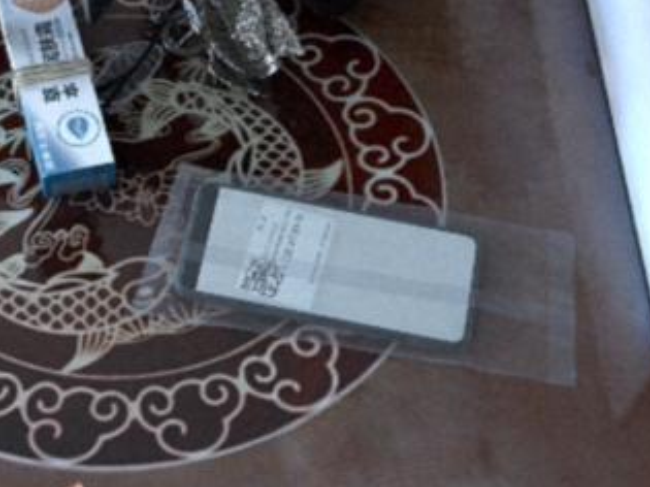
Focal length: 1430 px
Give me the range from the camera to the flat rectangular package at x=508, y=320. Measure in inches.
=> ~32.1 inches.
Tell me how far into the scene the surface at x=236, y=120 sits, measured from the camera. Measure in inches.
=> ~34.3 inches.
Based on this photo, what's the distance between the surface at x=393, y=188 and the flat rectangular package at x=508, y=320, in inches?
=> ~4.3 inches.
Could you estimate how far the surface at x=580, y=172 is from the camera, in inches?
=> ~34.6 inches.
